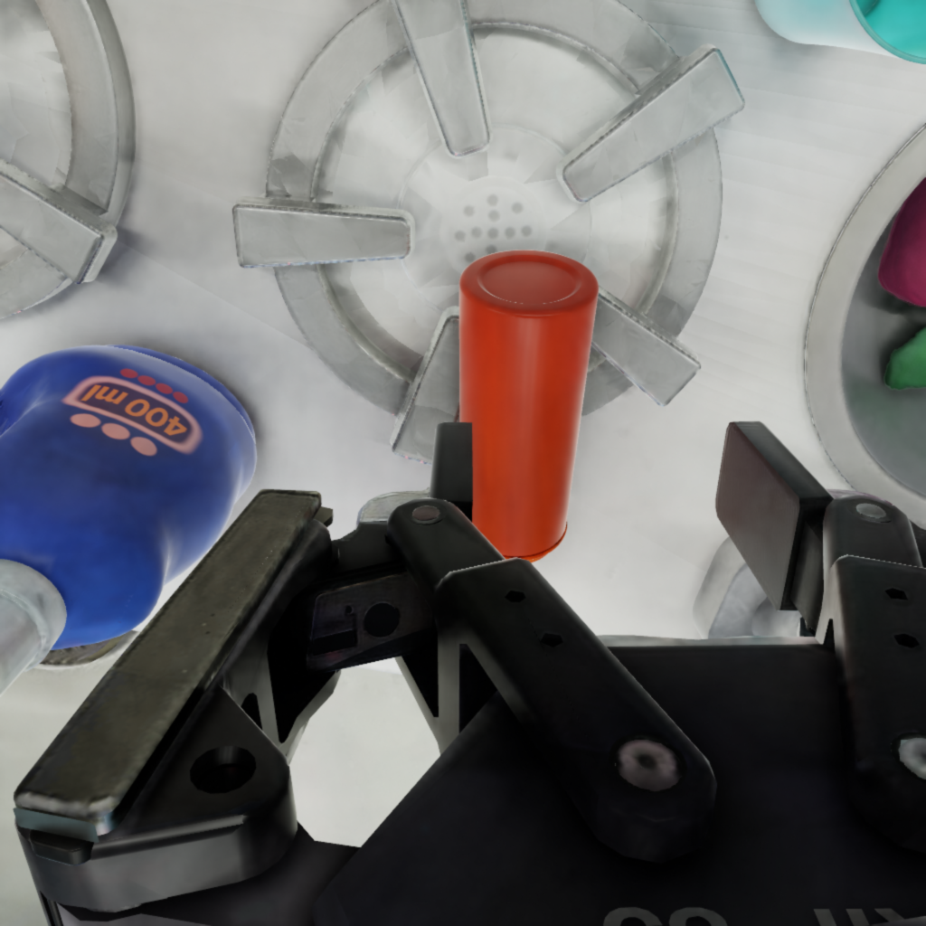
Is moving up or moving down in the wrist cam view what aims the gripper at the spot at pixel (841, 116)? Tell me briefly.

It's up.

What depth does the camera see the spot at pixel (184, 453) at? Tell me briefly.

Approximately 8.3 in.

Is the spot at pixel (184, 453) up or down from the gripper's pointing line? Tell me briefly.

It's down in the gripper's frame.

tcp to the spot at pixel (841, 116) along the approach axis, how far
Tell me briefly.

Around 3.7 in forward.

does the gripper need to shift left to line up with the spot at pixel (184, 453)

yes

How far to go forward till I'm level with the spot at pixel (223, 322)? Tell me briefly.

3.7 in from the fingertips.

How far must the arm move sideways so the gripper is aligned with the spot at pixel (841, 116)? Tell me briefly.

3.2 in to the right.

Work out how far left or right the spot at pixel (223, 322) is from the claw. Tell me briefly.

Estimate: 4.0 in to the left.

